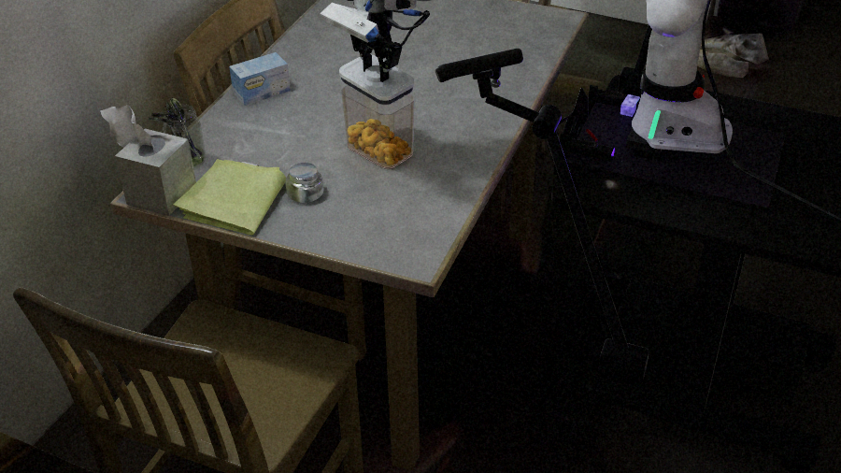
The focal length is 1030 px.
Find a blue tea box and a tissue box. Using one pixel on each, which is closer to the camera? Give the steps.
Blue tea box: at (264, 83), depth ≈ 254.8 cm
Tissue box: at (163, 155), depth ≈ 216.5 cm
Comparison: 216.5 < 254.8
Closer to the camera: tissue box
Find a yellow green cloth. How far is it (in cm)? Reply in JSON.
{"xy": [246, 199], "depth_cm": 221.2}
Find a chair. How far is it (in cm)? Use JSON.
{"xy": [230, 390], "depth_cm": 178.0}
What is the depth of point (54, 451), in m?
2.636
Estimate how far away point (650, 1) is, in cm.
210.5
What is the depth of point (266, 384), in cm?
223.5
